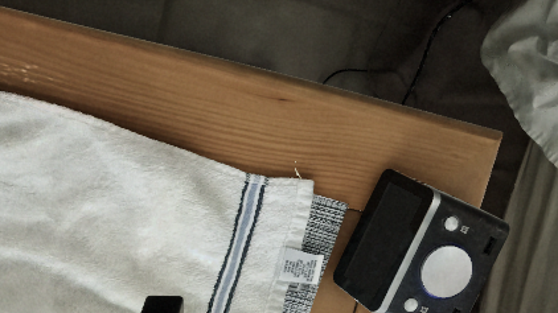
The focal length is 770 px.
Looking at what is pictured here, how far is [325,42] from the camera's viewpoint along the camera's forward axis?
3.991ft

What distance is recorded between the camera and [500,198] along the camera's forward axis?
103.1 centimetres

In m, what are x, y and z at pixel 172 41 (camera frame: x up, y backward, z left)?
(0.172, -1.154, 0.159)

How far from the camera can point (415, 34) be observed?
1188 millimetres

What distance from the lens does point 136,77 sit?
53.6cm

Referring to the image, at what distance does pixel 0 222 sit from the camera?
524 millimetres

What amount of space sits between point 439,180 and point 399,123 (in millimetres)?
58

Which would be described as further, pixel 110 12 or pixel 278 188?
pixel 110 12

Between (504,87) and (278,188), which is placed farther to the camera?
(504,87)

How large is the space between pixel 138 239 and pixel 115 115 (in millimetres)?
90

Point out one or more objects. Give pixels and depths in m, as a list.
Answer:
- black box (450, 248): 0.548 m

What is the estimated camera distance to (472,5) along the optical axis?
1077 mm

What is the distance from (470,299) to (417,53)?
65.4 centimetres

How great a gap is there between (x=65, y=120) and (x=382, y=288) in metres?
0.250

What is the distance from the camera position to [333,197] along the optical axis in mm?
591

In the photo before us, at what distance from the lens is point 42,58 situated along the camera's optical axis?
51.7cm

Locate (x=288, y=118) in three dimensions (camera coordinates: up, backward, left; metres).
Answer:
(0.028, -0.570, -0.007)

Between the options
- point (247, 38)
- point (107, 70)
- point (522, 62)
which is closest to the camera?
point (107, 70)
